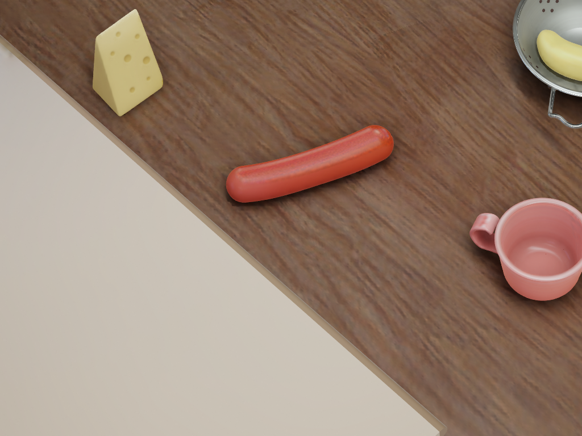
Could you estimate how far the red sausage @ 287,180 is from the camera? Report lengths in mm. 1115 millimeters
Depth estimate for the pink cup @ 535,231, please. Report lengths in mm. 1088 millimeters
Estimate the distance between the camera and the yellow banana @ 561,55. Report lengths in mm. 1141 millimeters
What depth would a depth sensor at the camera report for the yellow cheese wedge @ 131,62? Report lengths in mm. 1164 millimeters
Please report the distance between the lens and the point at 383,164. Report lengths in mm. 1140 millimeters
